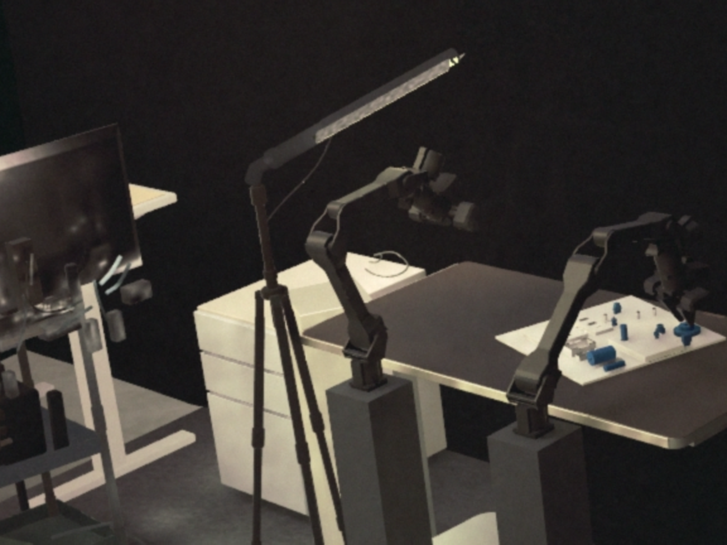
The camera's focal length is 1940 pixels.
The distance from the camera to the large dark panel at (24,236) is 5.2 meters.
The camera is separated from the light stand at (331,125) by 4.4 meters.
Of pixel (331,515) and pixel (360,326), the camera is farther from pixel (331,515).
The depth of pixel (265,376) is 5.5 meters.
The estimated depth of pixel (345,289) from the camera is 4.3 meters.
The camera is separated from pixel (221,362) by 5.7 meters.
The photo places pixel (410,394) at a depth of 4.4 meters.
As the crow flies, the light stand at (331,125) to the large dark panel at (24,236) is 1.1 meters.
